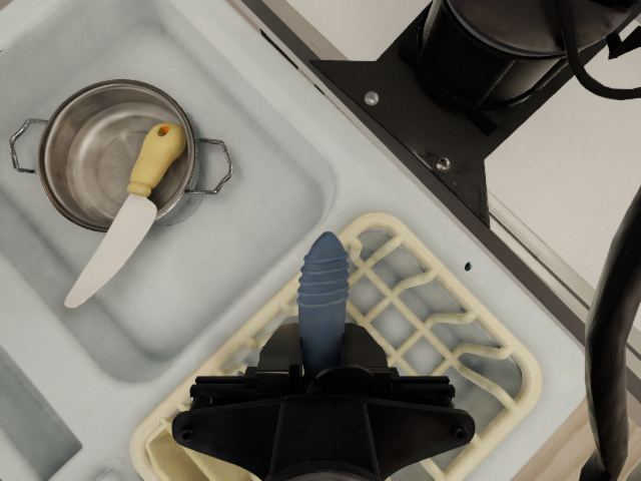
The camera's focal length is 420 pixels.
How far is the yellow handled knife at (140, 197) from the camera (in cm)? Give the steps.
Real size: about 12.2 cm
Edges: (91, 296), (177, 124)
Apparent size = sqrt((177 - 91)^2 + (296 - 124)^2) = 192 px
Distance = focal length * real size / apparent size = 420 * 12.2 / 192 = 26.7 cm
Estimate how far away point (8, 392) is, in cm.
24.4
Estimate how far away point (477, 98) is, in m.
0.26
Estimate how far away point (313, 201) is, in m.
0.29
